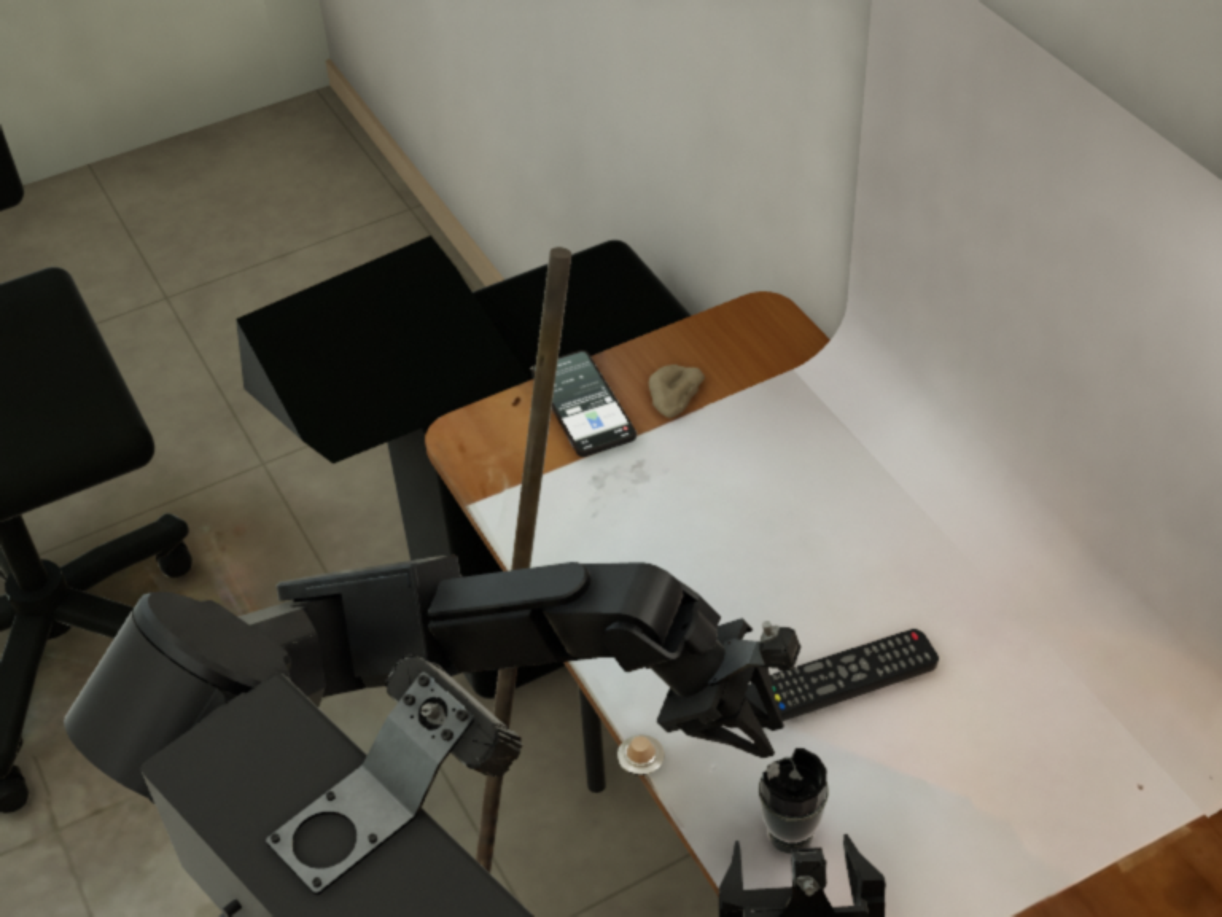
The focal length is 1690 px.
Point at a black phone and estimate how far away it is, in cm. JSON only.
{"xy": [587, 424], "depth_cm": 193.9}
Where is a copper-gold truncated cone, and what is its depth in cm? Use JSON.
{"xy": [643, 757], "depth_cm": 161.8}
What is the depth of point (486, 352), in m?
2.120
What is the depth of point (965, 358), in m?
1.784
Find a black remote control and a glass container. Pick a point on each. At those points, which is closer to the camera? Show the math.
Black remote control: at (867, 661), depth ~ 168.1 cm
Glass container: at (794, 812), depth ~ 149.0 cm
Comparison: 149.0 < 168.1
Answer: glass container
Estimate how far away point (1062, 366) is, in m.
1.629
